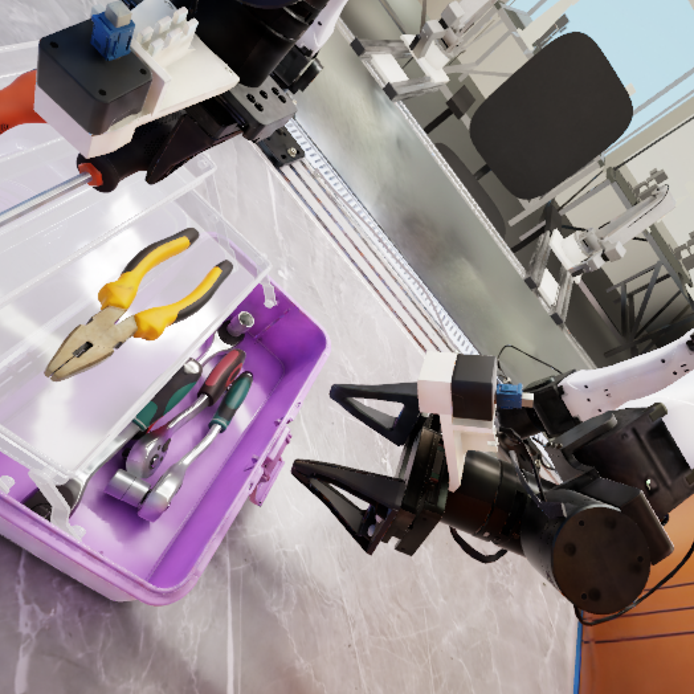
Operator: Where along the depth axis is the point at (433,367), counting from the camera? Tell me briefly.
Robot: I'd say 12 inches.
Operator: Calculate the distance from the point at (65,106) to the silver ratchet wrench near (151,509). Tell me briefly.
Robot: The distance is about 10 inches.
Operator: What's the spatial distance between the point at (433,367) and the point at (562,417)? Tell me briefly.
Robot: 17 inches or so.
Operator: Range to the point at (240,49)? Tell me briefly.
Robot: The point at (240,49) sits about 10 inches away.
Operator: Camera-to-silver ratchet wrench near (151,509) range? Tell me briefly.
Robot: Depth: 14 inches.
Operator: Which is the closer of the two, the point at (562,417) or the point at (65,106)? Tell me briefly.
Robot: It's the point at (65,106).
